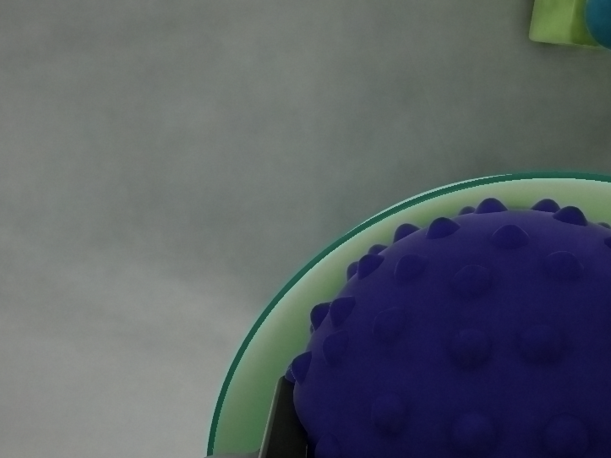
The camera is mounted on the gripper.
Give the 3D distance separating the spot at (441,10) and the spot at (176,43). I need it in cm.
I get 8.0 cm.
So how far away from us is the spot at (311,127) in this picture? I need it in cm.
Around 25.1 cm.
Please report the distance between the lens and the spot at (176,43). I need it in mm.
Close to 248 mm.
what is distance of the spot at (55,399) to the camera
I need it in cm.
Roughly 28.0 cm from the viewpoint.
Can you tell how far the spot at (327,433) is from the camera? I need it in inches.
5.0 in from the camera.
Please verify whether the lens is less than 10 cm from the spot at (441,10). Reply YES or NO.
NO.
